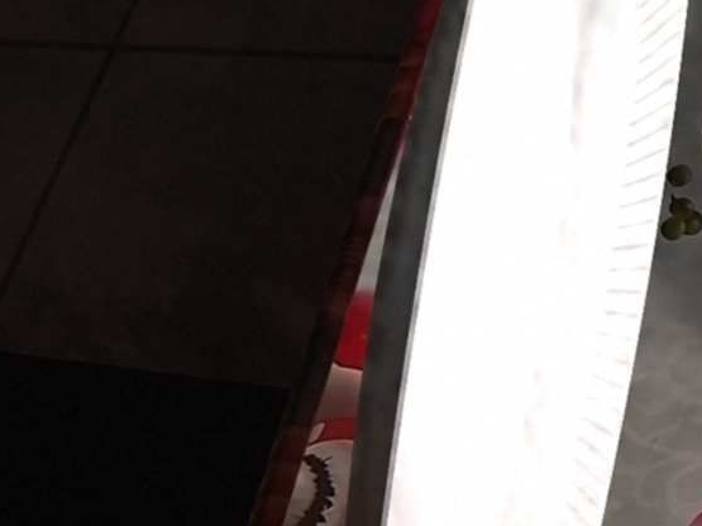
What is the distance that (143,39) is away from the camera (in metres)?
1.556

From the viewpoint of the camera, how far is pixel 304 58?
1471mm

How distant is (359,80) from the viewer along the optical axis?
143.3cm

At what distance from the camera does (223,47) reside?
1.514 meters

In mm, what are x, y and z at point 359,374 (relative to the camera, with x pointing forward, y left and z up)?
(421, -3, -32)

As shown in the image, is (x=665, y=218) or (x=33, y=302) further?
(x=33, y=302)

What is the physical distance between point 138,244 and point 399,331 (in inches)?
51.46

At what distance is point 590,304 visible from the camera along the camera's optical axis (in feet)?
0.796

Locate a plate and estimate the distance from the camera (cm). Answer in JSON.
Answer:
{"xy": [568, 180], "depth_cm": 23.3}

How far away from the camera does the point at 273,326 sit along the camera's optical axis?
4.295 ft

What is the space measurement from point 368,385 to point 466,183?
35 millimetres

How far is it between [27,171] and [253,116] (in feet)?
0.807

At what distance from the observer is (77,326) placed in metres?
1.378

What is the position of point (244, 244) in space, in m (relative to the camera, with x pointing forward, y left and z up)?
(1.369, 0.099, 0.017)

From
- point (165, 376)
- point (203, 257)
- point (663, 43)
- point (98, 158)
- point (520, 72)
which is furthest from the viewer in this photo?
point (98, 158)

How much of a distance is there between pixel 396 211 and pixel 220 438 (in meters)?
0.850

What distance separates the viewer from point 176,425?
3.200ft

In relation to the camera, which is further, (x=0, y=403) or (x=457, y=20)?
(x=0, y=403)
